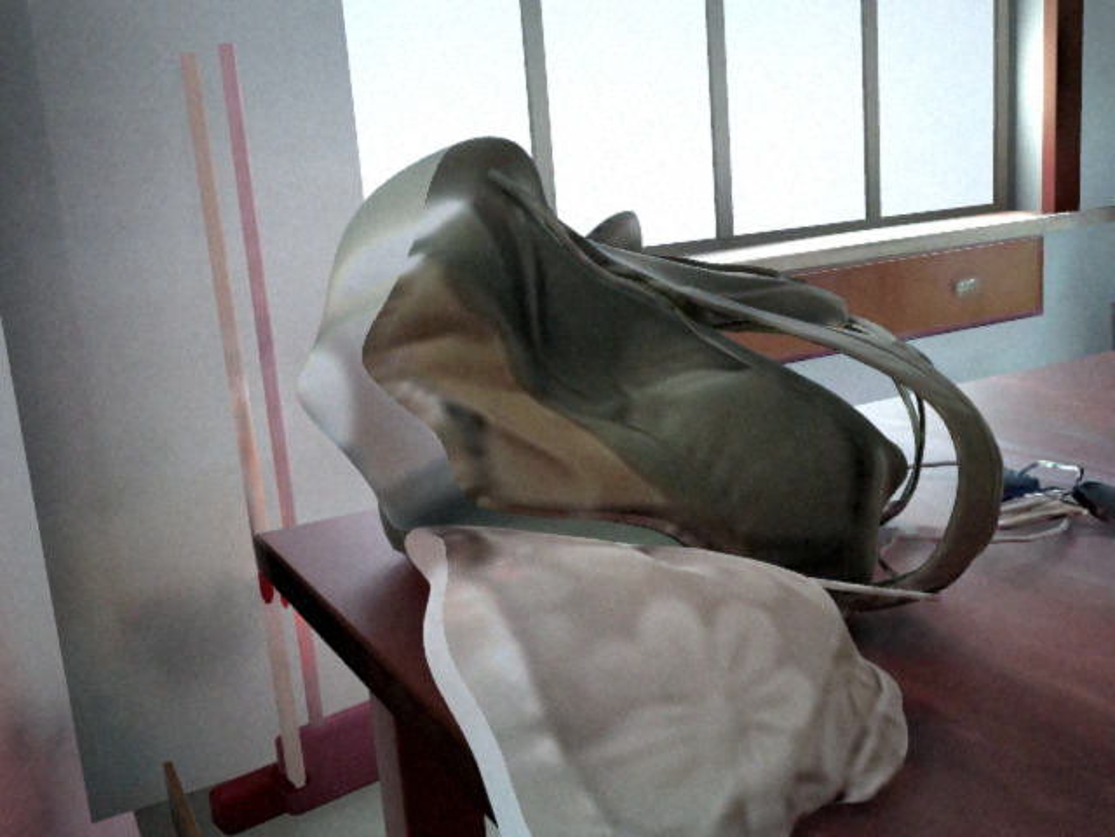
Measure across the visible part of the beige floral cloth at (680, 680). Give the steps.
Actual size: about 17.5 cm
Opposite edges: (435, 680), (893, 680)
Size in pixels = 893 - 435 = 458 px
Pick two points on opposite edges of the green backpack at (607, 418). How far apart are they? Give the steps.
Actual size: about 31.8 cm
Opposite edges: (327, 285), (953, 582)
Size in pixels = sqrt((953 - 327)^2 + (582 - 285)^2) = 693 px
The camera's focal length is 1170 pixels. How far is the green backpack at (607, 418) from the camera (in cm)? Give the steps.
Depth = focal length * actual size / size in pixels = 1170 * 31.8 / 693 = 53.7 cm
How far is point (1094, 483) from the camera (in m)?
0.675
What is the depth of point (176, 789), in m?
1.739
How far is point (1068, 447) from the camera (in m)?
0.826
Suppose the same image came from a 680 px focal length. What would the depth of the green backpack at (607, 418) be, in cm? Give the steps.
Depth = focal length * actual size / size in pixels = 680 * 31.8 / 693 = 31.2 cm
